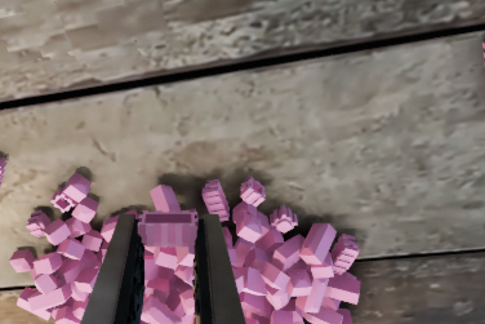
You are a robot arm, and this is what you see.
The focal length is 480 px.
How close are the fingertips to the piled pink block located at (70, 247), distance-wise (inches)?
3 in

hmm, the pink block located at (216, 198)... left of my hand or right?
Right

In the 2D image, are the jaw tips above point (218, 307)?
Yes

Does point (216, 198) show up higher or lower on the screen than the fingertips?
Higher

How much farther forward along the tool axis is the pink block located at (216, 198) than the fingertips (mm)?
50 mm

